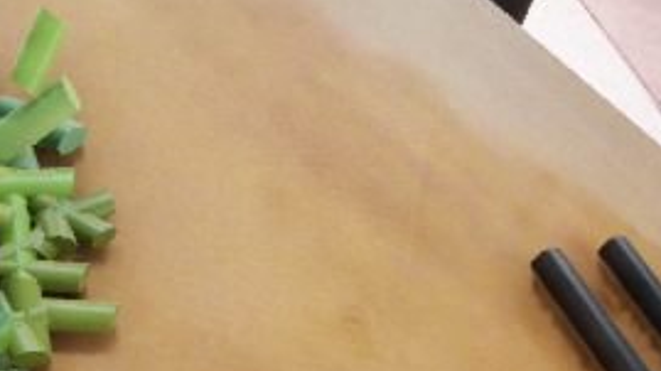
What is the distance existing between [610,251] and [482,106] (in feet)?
0.15

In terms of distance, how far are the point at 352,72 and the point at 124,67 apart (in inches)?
1.72

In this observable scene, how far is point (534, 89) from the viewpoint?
0.19 m

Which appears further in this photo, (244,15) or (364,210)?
(244,15)

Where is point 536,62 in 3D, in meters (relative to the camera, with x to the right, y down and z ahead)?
(0.050, -0.030, 0.195)

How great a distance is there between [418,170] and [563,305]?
3.8 centimetres

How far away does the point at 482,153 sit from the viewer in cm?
16.2

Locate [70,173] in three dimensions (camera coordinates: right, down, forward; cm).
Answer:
(-3.5, -0.1, 12.2)

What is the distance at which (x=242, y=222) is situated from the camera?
5.12 inches

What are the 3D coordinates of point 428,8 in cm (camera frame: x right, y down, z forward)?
(2.4, -4.2, 19.9)

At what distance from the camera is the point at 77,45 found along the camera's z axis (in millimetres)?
151

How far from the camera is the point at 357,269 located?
0.423 ft

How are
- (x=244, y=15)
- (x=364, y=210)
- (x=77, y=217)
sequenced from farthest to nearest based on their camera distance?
1. (x=244, y=15)
2. (x=364, y=210)
3. (x=77, y=217)

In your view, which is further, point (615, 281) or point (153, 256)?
point (615, 281)

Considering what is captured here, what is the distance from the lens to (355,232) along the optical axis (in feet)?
0.44

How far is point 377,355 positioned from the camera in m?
0.12

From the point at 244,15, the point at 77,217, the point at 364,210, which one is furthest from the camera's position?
the point at 244,15

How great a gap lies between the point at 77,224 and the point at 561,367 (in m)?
0.07

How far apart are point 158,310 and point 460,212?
5.8cm

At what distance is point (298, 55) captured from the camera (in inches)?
6.62

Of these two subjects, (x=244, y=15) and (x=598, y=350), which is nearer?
(x=598, y=350)

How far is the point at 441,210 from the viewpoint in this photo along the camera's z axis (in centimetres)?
14.5

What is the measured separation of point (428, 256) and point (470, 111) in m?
0.05
